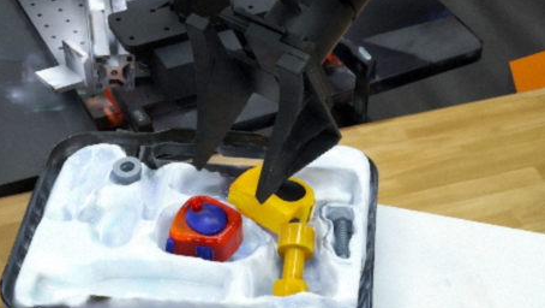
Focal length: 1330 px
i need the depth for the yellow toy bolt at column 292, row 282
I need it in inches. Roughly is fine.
40 inches.

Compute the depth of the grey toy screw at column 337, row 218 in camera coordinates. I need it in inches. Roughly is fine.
42 inches.

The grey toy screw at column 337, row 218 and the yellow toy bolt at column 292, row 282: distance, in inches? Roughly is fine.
3 inches.

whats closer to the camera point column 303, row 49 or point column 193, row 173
Point column 303, row 49.

